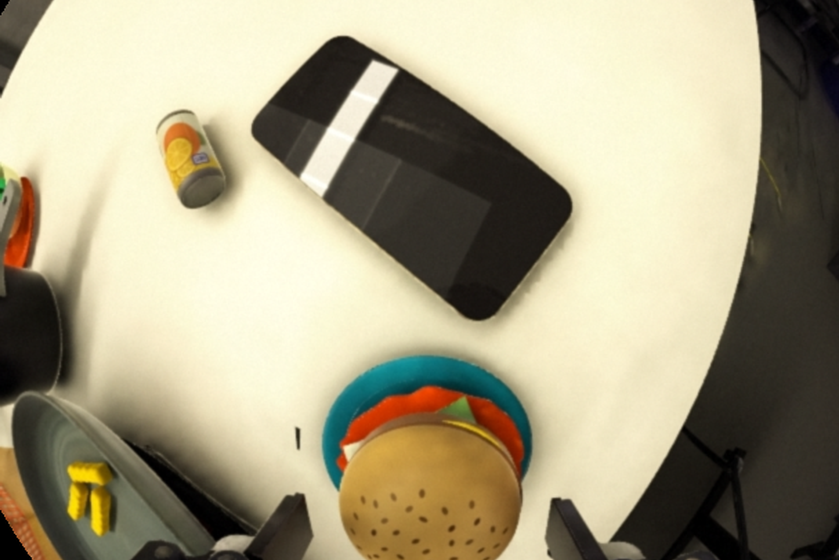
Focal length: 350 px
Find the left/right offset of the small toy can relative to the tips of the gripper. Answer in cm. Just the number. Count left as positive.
11.2
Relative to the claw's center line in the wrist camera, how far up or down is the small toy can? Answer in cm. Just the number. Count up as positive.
14.2
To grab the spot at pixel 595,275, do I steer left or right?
right
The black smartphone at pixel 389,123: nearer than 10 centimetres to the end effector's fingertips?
no
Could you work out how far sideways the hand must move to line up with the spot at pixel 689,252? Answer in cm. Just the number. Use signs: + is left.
-14.0
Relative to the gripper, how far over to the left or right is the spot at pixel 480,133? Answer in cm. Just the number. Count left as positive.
-2.2
